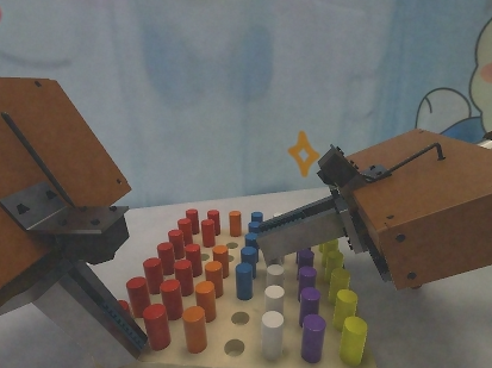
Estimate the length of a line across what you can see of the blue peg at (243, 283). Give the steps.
Physical span ≈ 3.2 cm
Opposite edges: (243, 263), (243, 301)
Span in pixels = 301 - 263 = 38 px
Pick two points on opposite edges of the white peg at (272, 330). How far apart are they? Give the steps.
Physical span ≈ 3.2 cm
Opposite edges: (272, 310), (272, 359)
Span in pixels = 359 - 310 = 49 px
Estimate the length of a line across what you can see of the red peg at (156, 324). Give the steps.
Physical span ≈ 3.2 cm
Opposite edges: (152, 303), (161, 349)
Span in pixels = √((161 - 152)² + (349 - 303)²) = 47 px
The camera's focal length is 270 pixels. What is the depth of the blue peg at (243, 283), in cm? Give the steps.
Distance from the camera = focal length × physical span / span in pixels = 270 × 3.2 / 38 = 22.7 cm
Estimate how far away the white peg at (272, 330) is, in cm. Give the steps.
Distance from the camera = focal length × physical span / span in pixels = 270 × 3.2 / 49 = 17.6 cm
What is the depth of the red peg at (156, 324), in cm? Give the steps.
Distance from the camera = focal length × physical span / span in pixels = 270 × 3.2 / 47 = 18.4 cm
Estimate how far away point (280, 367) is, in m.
0.176
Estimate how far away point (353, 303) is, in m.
0.191
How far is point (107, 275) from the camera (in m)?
0.284
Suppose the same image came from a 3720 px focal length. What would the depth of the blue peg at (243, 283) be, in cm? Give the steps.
Distance from the camera = focal length × physical span / span in pixels = 3720 × 3.2 / 38 = 313.3 cm
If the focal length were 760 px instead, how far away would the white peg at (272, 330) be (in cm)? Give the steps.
Distance from the camera = focal length × physical span / span in pixels = 760 × 3.2 / 49 = 49.6 cm
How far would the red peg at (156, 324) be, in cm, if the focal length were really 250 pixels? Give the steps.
Distance from the camera = focal length × physical span / span in pixels = 250 × 3.2 / 47 = 17.0 cm
